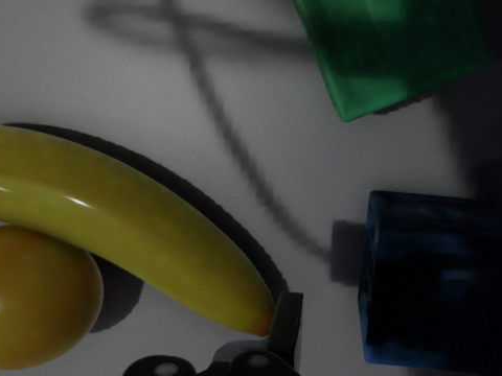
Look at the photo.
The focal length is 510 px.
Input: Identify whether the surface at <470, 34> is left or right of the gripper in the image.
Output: right
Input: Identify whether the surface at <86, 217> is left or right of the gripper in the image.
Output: left
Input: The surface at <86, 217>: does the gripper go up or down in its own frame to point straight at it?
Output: up
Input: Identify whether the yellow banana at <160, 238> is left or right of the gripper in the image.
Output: left
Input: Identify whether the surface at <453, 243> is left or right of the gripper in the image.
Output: right
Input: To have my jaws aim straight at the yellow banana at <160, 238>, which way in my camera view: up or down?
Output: up
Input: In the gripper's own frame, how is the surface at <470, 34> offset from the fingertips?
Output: 0.5 inches right, 3.5 inches up and 0.8 inches forward
